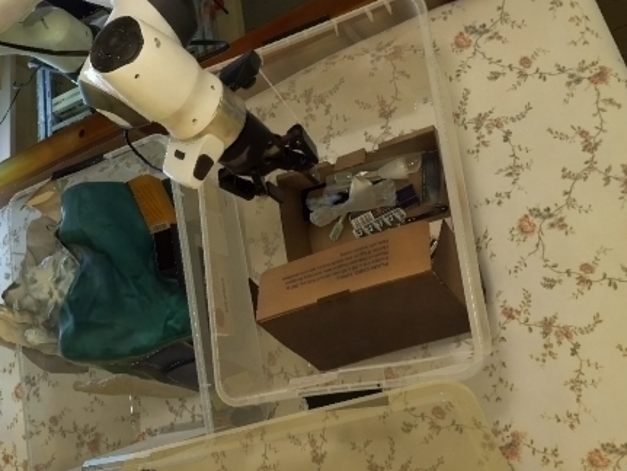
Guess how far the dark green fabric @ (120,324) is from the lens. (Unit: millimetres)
1101 millimetres
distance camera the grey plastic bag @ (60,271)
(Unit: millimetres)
1205 millimetres
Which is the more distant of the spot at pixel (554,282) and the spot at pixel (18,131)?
The spot at pixel (18,131)
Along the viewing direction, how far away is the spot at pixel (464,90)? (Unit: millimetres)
1167 millimetres
